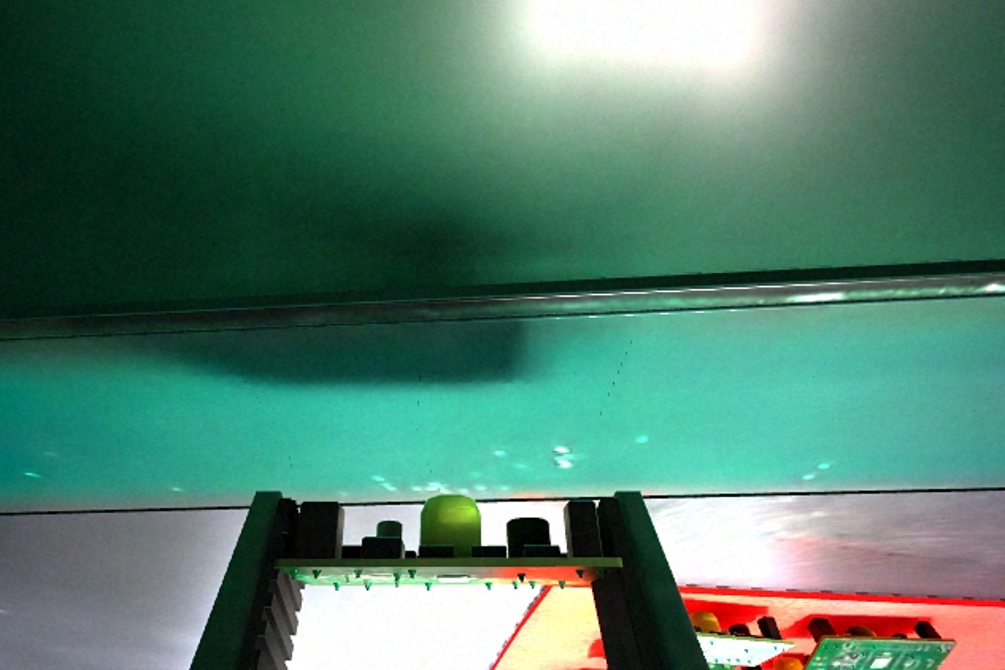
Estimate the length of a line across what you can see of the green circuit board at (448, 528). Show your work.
True size ≈ 1.7 cm
Edges: (448, 494), (448, 585)
Size in the image = 585 - 494 = 91 px
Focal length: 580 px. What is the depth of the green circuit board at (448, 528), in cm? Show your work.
Distance = focal length * true size / size in the image = 580 * 1.7 / 91 = 10.8 cm
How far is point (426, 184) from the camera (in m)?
0.115
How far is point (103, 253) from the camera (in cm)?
12.7
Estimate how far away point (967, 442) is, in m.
0.166
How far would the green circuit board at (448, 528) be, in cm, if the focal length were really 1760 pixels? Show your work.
Distance = focal length * true size / size in the image = 1760 * 1.7 / 91 = 32.9 cm
